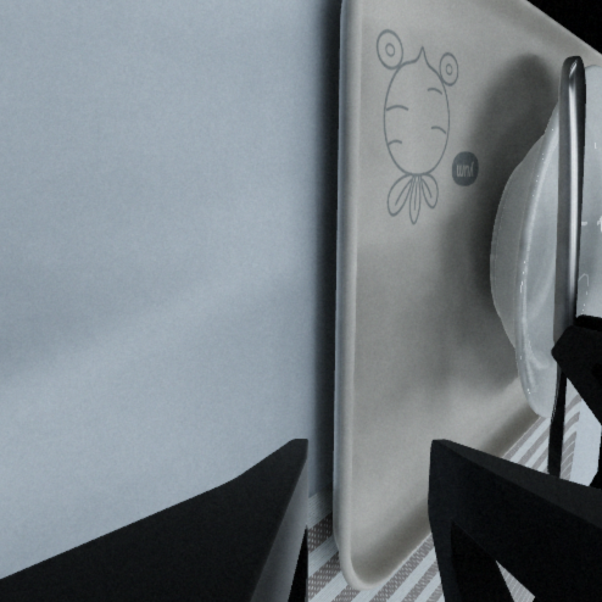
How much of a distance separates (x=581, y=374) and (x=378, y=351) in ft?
0.256

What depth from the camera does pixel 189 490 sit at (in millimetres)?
166

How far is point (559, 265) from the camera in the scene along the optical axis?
194 mm

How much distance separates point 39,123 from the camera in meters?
0.114

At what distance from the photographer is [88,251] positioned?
128 mm

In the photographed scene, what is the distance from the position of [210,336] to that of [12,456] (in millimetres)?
59

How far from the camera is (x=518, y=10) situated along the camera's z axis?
26.3 cm

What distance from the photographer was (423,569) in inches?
12.33

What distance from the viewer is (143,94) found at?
131 millimetres

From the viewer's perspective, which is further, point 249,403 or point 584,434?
point 584,434

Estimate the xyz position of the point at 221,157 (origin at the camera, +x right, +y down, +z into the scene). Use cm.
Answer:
(-2.3, -4.2, 15.3)

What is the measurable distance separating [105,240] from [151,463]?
65 millimetres

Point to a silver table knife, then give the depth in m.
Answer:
(577, 106), 0.166 m

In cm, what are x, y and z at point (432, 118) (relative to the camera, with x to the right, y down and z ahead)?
(5.8, -8.1, 23.1)

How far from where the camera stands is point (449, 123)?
243mm

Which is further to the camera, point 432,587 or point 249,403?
point 432,587

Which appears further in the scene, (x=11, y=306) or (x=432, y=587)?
(x=432, y=587)

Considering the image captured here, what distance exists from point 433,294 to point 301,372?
0.300 ft
